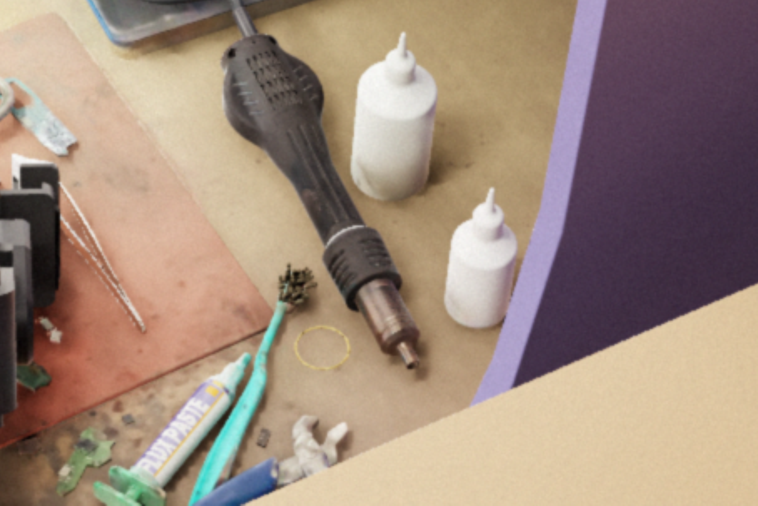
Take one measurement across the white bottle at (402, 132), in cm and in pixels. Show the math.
Actual size: about 4.2 cm
Edge pixels: (354, 128), (432, 136)
Apparent size = sqrt((432 - 354)^2 + (136 - 128)^2) = 78 px
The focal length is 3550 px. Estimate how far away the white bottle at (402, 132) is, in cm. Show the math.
Depth = focal length * actual size / apparent size = 3550 * 4.2 / 78 = 191.2 cm
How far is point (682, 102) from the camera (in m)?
1.537
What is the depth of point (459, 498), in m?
1.375
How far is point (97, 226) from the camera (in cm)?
189.5
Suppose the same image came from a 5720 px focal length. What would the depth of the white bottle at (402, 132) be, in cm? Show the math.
Depth = focal length * actual size / apparent size = 5720 * 4.2 / 78 = 308.0 cm
